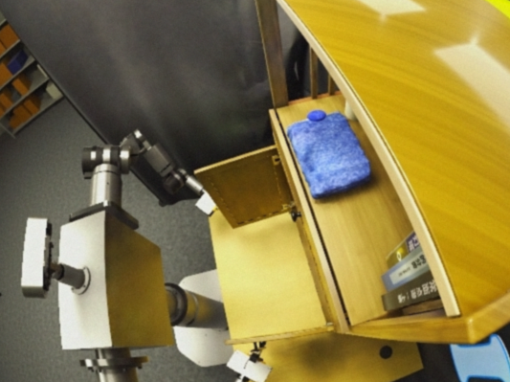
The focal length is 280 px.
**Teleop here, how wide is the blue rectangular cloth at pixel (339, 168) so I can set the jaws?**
13.5 centimeters

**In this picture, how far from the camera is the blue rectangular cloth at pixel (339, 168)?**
53.7 centimeters

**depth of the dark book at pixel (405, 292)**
34.8 centimeters

